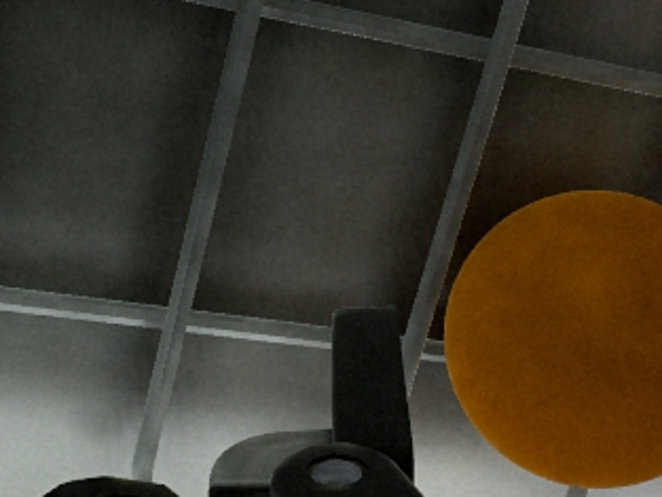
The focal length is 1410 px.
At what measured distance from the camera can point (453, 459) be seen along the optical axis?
22.0 cm

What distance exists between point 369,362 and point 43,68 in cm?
5.8

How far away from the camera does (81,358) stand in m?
0.193

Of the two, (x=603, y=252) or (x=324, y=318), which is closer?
(x=603, y=252)

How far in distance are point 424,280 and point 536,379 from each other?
2.8 cm

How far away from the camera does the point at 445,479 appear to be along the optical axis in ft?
0.725

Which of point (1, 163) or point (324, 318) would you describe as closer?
point (1, 163)

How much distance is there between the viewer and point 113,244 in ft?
0.616

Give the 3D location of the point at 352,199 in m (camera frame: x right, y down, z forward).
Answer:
(0.003, -0.007, 0.196)

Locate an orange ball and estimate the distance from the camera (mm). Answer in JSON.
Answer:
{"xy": [603, 383], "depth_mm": 173}

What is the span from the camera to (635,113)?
205mm

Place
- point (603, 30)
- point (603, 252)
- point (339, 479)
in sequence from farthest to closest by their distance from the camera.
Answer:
point (603, 30) > point (603, 252) > point (339, 479)

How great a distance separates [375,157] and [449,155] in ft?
0.036

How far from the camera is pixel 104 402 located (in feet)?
0.646

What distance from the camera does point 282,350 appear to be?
0.664 feet

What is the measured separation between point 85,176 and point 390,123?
1.66 inches

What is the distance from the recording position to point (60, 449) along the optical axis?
0.198 metres

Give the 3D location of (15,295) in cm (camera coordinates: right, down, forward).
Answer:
(-4.1, 0.6, 18.3)
